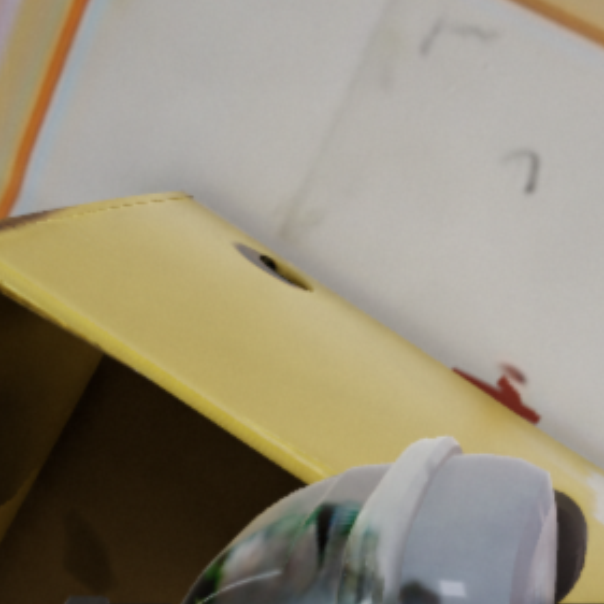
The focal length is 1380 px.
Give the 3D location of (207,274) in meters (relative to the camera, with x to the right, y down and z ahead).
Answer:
(-0.018, -0.005, 0.272)

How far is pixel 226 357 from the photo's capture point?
0.779 feet

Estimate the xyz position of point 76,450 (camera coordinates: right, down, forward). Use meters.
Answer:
(-0.056, 0.037, 0.345)

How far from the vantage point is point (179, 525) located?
34.2cm

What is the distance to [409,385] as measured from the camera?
0.946 ft

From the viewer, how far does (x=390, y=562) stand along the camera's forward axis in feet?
0.416

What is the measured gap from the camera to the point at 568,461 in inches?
12.27

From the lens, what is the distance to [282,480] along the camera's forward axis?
33.5 cm

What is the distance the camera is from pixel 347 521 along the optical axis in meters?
0.137

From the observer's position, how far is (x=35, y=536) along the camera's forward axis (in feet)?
1.150

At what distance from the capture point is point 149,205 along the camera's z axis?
296 millimetres

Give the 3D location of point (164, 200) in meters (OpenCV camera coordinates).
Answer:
(-0.030, -0.022, 0.310)
